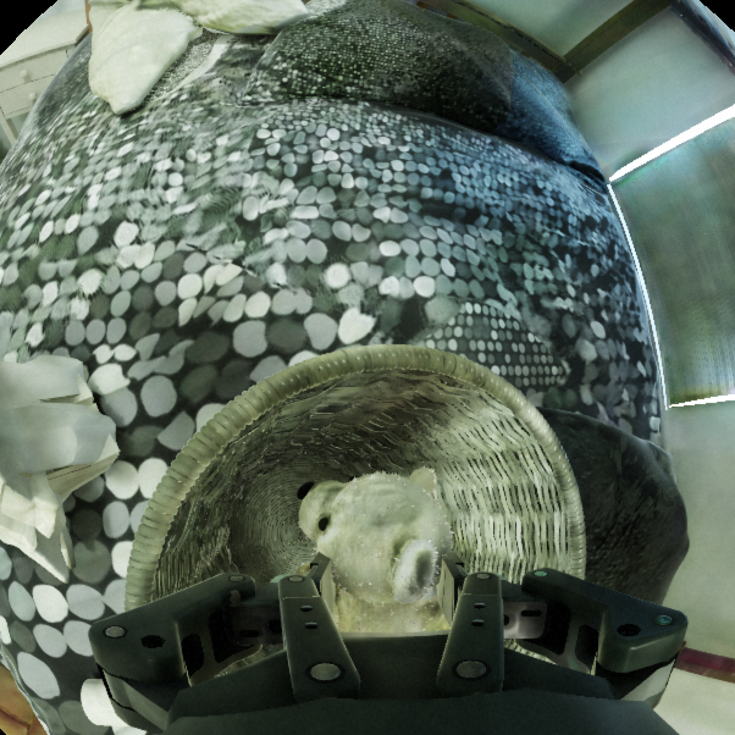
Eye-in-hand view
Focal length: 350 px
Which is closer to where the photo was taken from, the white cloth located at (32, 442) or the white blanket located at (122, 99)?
white cloth
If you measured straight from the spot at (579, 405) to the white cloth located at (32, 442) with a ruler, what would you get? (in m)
0.756
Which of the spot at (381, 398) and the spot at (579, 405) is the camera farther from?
spot at (579, 405)
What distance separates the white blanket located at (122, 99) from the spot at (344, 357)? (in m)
0.566
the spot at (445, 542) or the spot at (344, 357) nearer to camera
spot at (445, 542)
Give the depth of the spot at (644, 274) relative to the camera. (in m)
0.824
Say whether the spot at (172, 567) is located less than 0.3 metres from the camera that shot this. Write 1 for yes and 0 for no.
1
